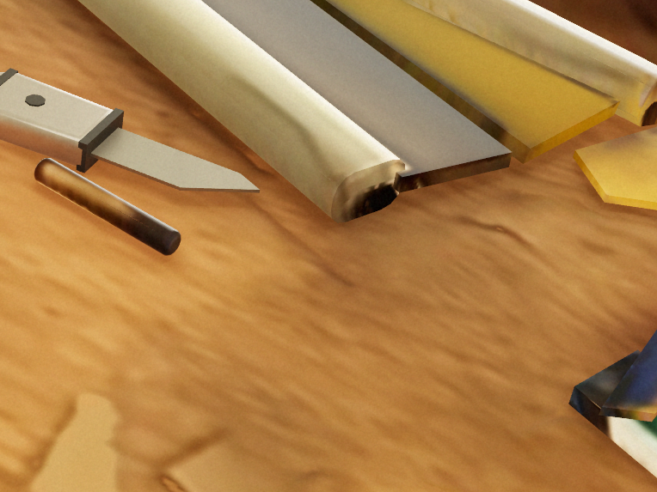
[request] Depth ordering question: the spot at (x=522, y=75) in front of the brown black pin at (x=116, y=217) relative to the camera?
[reply] No.
[request] How far off is the spot at (x=503, y=78) from whoever took this picture in centimeters? Roughly is fine.
[reply] 39
[request] how far the brown black pin at (x=116, y=217) from the flat yellow pentagon at (x=623, y=174)
Give it in centimeters. Roughly is fine.
[reply] 12
[request] Any idea how far the long cream bar at (x=352, y=134) is from the spot at (x=410, y=61) in centimeters? Roughly is fine.
[reply] 5
[request] Tell me how far into the scene the long cream bar at (x=352, y=134) sits, measured from the camera. Give it in centimeters. Roughly is fine.
[reply] 35
